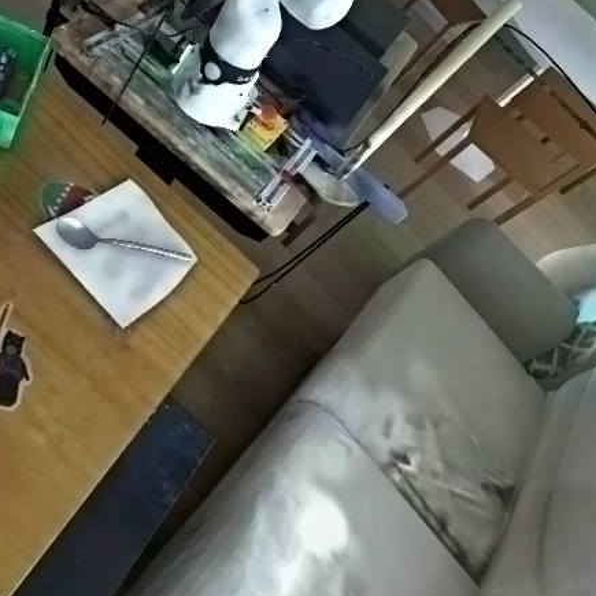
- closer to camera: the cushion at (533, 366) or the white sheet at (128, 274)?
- It looks like the white sheet is nearer.
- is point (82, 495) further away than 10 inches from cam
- yes
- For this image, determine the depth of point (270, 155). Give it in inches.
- 47.0 inches, roughly.
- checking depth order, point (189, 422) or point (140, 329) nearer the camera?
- The nearer one is point (140, 329).
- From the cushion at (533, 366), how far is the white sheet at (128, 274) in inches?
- I get 67.1 inches.
